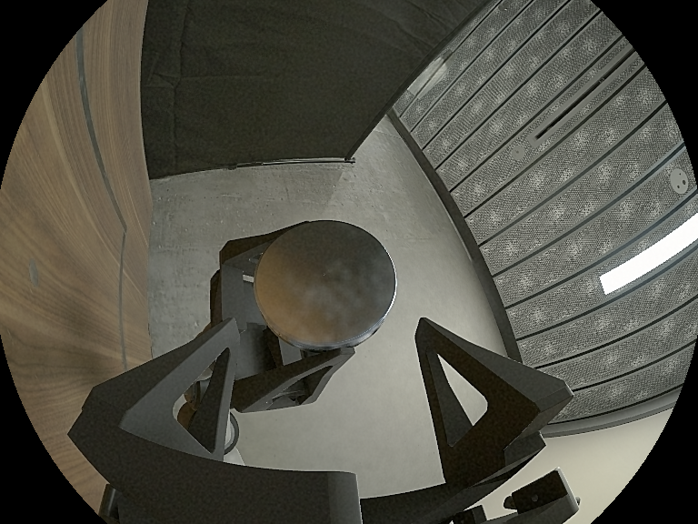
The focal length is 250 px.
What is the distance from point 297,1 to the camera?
345 mm

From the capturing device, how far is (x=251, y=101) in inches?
23.79

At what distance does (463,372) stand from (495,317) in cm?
144.1

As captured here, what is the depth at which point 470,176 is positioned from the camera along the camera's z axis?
1.30 metres

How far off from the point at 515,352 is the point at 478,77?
1678 mm

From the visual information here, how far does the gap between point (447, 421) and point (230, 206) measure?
2.866ft

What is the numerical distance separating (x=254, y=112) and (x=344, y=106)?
324mm

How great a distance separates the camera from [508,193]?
3.639ft

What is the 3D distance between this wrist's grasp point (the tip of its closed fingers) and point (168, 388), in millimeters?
76

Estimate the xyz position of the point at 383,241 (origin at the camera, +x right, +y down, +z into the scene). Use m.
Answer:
(0.149, -0.089, 1.061)

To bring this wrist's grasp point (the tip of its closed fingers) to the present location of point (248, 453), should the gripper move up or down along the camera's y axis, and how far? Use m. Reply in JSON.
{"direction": "down", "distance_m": 0.465}

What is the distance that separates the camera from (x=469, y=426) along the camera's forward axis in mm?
81

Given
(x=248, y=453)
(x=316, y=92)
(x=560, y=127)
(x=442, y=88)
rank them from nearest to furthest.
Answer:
(x=248, y=453)
(x=316, y=92)
(x=560, y=127)
(x=442, y=88)

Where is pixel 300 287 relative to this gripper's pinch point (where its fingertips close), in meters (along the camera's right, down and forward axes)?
(-0.016, -0.018, 0.017)

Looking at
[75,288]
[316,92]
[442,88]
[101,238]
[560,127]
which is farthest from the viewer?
[442,88]

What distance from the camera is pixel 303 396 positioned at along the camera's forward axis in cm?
15.5

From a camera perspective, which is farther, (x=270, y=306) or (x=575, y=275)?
(x=575, y=275)

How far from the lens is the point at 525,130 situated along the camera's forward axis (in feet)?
3.10

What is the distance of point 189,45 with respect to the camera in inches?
12.84

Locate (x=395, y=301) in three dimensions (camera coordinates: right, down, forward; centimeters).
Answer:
(18.3, 15.4, 93.9)

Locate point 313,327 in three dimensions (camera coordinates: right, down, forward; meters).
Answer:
(-0.018, 0.033, 0.120)

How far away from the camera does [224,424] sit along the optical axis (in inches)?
3.13

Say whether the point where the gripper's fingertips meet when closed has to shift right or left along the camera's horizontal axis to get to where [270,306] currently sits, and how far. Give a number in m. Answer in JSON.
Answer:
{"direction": "left", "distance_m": 0.031}

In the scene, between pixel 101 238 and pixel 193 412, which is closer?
pixel 193 412

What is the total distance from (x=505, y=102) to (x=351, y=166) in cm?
100.6

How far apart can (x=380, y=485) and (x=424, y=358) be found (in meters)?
0.81

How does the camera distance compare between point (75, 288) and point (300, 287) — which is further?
point (75, 288)
